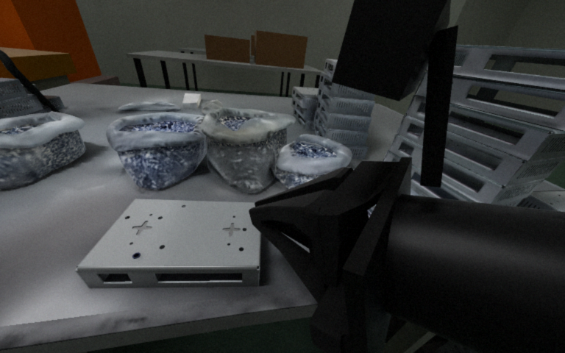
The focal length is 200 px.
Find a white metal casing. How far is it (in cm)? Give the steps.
Location: (185, 265)
Edges: (97, 243), (261, 243)
Size in the image = 261 - 97 = 164 px
Actual size ≈ 13.6 cm
Distance from the camera = focal length × actual size / size in the image = 200 × 13.6 / 164 = 16.6 cm
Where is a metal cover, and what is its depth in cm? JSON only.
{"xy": [542, 142], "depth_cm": 17.0}
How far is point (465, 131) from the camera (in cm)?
22.1
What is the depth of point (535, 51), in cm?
17.1
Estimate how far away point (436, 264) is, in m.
0.07
